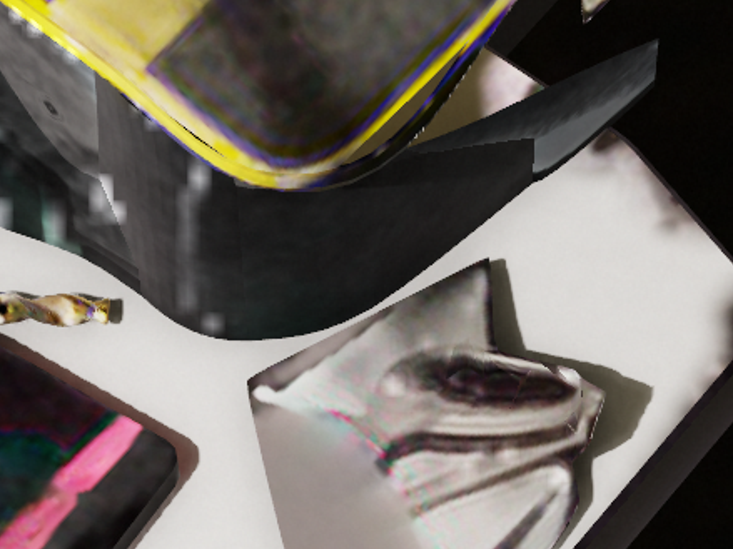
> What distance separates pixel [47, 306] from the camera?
34.4 inches
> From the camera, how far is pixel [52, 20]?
31.5 inches
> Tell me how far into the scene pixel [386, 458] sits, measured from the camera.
33.5 inches
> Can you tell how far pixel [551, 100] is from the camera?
34.1 inches
